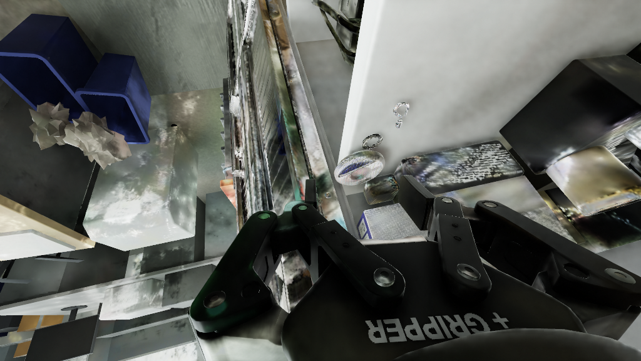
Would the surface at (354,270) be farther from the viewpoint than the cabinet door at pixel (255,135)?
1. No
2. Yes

1

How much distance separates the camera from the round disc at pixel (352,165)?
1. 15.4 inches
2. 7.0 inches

2

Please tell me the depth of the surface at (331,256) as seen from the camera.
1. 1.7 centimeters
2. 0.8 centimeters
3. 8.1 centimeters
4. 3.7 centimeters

3

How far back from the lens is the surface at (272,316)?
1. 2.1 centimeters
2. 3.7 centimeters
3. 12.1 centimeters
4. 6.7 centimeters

4

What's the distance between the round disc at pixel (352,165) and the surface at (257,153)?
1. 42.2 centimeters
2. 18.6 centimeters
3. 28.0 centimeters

3

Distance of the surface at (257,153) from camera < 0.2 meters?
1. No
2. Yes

1

